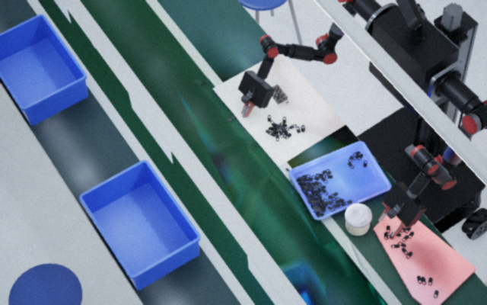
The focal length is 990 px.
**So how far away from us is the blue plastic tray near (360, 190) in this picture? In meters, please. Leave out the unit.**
3.88

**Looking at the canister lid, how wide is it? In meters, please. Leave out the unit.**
0.10

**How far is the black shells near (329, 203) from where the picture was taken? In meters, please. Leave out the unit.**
3.85

